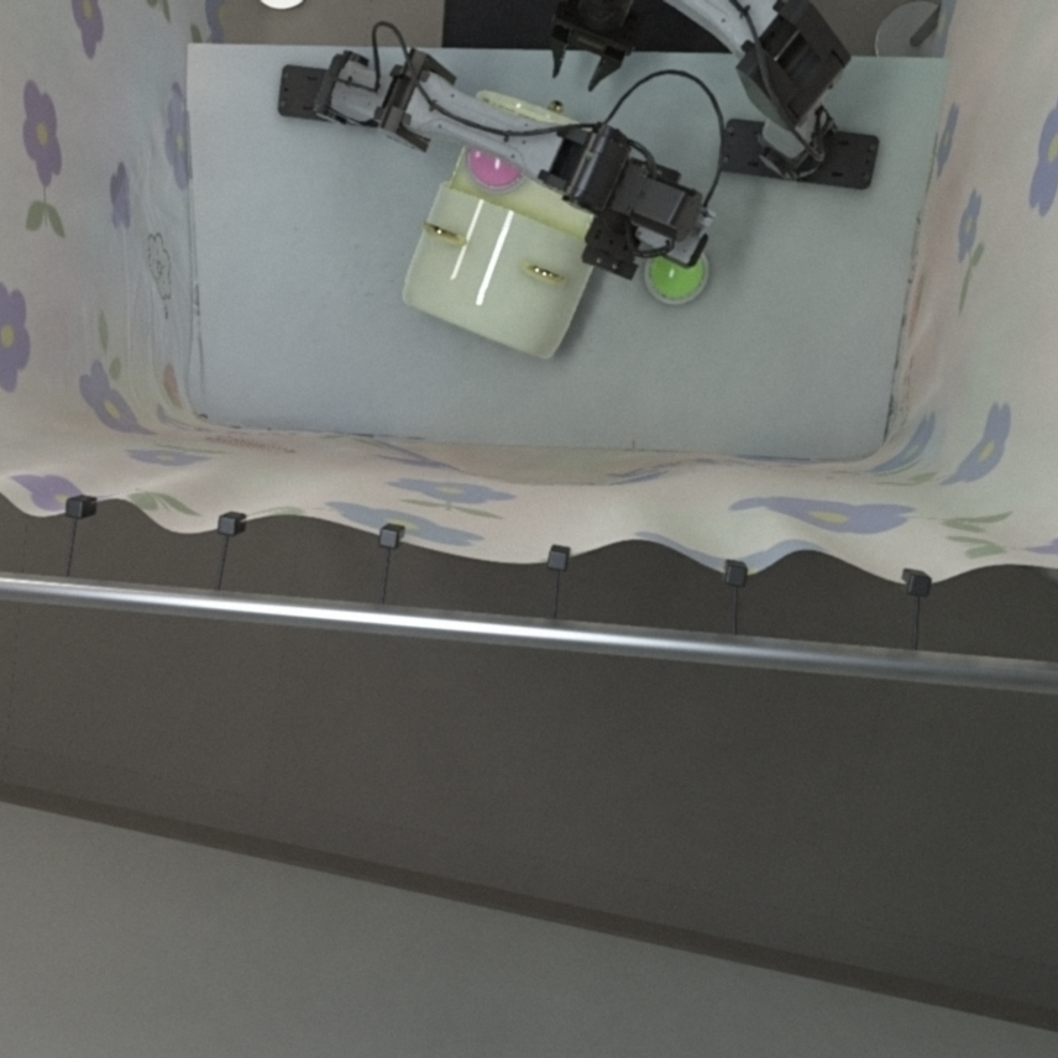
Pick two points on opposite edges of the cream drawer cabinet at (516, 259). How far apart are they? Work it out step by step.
Actual size ≈ 22.1 cm
Edges: (427, 221), (584, 288)
Size in the image = √((584 − 427)² + (288 − 221)²) = 171 px
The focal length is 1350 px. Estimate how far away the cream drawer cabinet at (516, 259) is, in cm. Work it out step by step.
Distance from the camera = focal length × actual size / size in the image = 1350 × 22.1 / 171 = 174.5 cm
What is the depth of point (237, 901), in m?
2.647
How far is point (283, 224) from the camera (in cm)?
195.4
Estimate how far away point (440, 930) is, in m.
2.655
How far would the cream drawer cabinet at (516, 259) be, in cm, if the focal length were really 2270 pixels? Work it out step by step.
Distance from the camera = focal length × actual size / size in the image = 2270 × 22.1 / 171 = 293.4 cm
